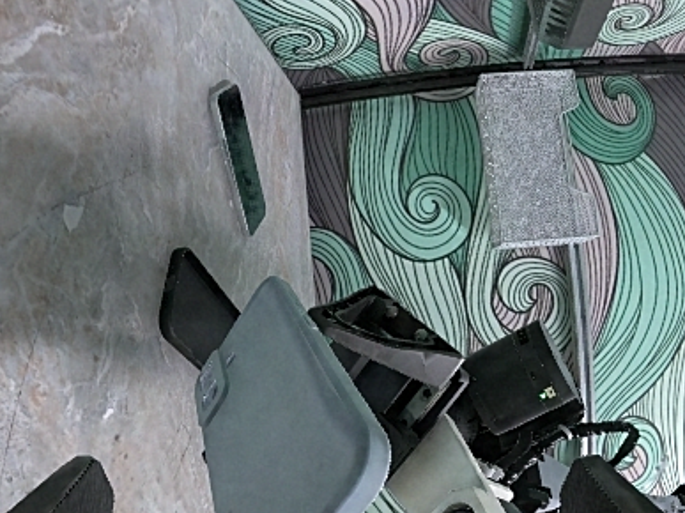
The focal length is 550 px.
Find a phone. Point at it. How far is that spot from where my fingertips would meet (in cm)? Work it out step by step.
Where the fingertips would meet: at (336, 488), depth ≈ 9.7 cm
Phone: at (229, 105), depth ≈ 50.0 cm
Ahead = object depth - fingertip depth = 50.0 - 9.7 = 40.3 cm
Right of the fingertips ≈ -10.0 cm
Down from the fingertips ≈ -20.3 cm
Straight-line distance = √(ahead² + right² + down²) = √(40.3² + (-10.0)² + (-20.3)²) = 46.2 cm
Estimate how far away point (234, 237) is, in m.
0.515
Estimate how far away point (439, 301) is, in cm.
85.9
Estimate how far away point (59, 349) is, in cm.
25.3
